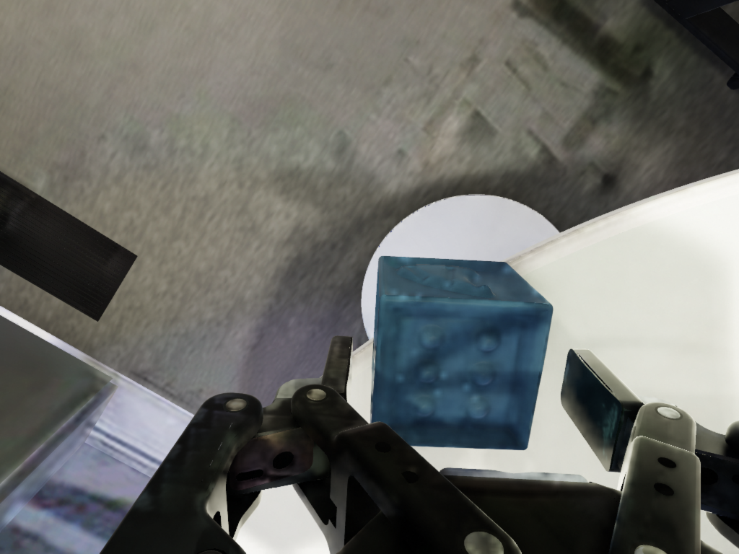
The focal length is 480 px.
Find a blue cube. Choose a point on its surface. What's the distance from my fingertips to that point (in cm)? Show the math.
Where the fingertips would meet: pixel (454, 358), depth ≈ 17.3 cm
Blue cube: pixel (486, 344), depth ≈ 15.3 cm
Ahead = object depth − fingertip depth = 15.3 − 17.3 = -2.0 cm
Right of the fingertips ≈ 0.7 cm
Down from the fingertips ≈ -0.8 cm
Total distance = √(ahead² + right² + down²) = √((-2.0)² + 0.7² + (-0.8)²) = 2.3 cm
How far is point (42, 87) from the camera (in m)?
1.179
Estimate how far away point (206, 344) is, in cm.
137.5
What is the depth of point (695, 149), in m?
1.211
